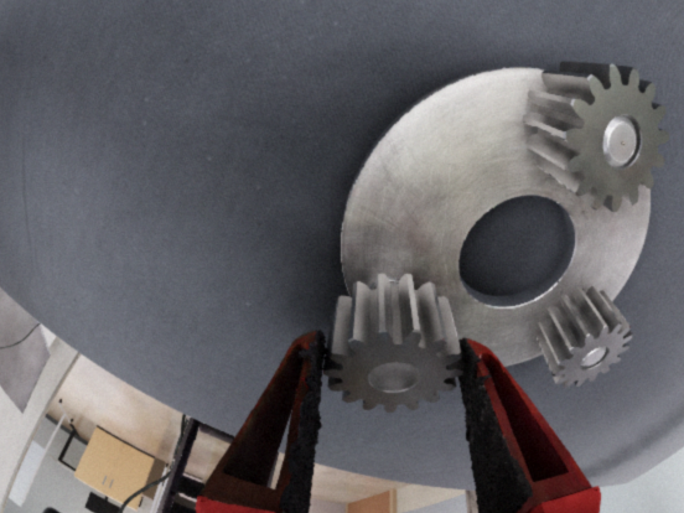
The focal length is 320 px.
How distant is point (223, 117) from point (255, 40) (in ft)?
0.094

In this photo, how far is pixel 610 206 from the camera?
6.7cm

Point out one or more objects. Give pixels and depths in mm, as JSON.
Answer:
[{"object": "silver gear", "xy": [566, 125], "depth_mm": 60}, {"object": "planetary gear", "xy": [373, 351], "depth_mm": 82}]

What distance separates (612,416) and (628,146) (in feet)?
0.970

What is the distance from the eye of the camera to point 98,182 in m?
0.112

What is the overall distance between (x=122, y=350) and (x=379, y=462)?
0.751 ft

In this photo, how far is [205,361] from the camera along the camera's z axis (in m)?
0.171

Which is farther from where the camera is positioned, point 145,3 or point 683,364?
point 683,364

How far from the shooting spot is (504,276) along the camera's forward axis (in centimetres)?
12.1

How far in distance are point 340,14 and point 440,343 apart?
0.100 meters

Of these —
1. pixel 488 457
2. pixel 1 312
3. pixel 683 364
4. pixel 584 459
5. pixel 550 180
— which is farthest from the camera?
pixel 1 312

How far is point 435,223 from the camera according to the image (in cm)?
10.3

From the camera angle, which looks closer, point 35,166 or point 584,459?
point 35,166

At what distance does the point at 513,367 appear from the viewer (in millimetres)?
153

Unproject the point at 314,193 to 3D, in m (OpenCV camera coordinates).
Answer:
(-0.010, -0.022, 0.110)

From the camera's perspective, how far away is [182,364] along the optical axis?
0.177 m

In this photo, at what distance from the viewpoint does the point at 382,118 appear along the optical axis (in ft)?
0.307

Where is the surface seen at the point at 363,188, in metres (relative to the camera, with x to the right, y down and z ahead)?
(0.007, -0.022, 0.099)
